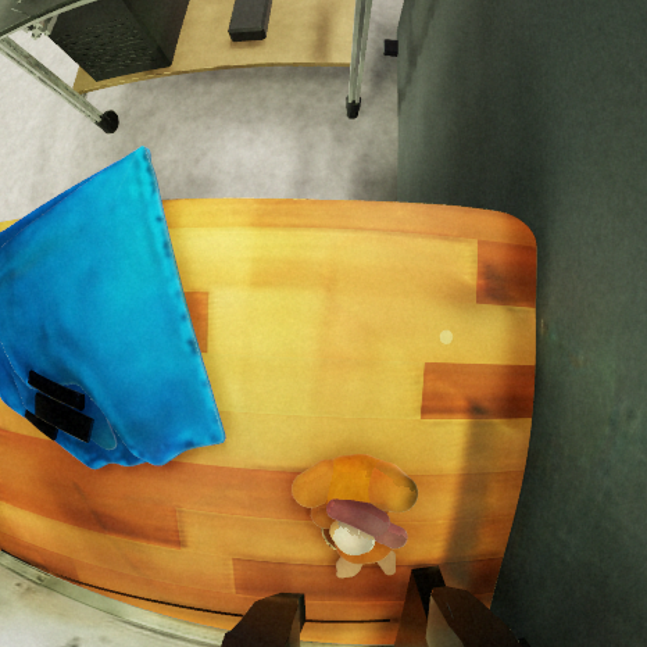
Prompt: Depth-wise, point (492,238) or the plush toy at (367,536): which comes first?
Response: The plush toy at (367,536)

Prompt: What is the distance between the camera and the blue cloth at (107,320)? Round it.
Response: About 7 in

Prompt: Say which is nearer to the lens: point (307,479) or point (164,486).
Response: Point (307,479)

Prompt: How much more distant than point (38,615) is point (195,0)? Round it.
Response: About 15 in

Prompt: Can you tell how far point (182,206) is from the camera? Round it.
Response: About 7 in

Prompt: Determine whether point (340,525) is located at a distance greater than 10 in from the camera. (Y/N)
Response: N

